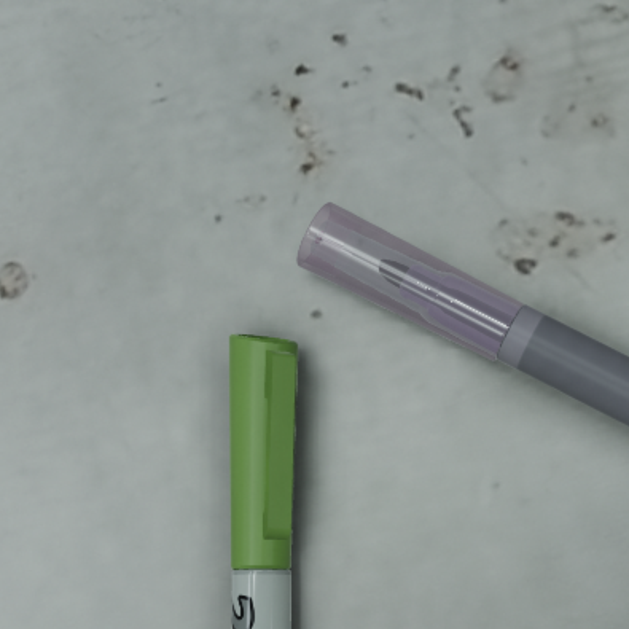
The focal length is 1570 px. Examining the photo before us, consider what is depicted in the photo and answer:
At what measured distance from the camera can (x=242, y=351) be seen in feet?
0.91

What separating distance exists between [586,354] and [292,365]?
0.05 metres

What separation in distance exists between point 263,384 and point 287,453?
13 mm

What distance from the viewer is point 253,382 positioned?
0.28m

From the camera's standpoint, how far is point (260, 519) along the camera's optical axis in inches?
10.67

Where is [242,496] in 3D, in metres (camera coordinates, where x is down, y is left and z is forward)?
(0.031, 0.012, 0.273)

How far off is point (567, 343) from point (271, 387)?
52mm

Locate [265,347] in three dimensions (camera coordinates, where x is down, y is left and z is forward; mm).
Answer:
(6, 9, 277)

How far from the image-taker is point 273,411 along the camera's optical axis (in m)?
0.27

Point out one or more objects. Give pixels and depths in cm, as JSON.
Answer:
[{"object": "green pen cap", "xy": [276, 378], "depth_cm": 27.3}, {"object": "pale purple pen cap", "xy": [425, 301], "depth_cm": 27.5}, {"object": "white pen", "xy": [263, 604], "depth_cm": 26.9}]

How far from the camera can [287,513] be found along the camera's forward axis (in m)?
0.27

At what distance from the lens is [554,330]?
0.27 meters

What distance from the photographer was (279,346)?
10.92 inches

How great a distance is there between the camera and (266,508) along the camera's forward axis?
27.0 cm
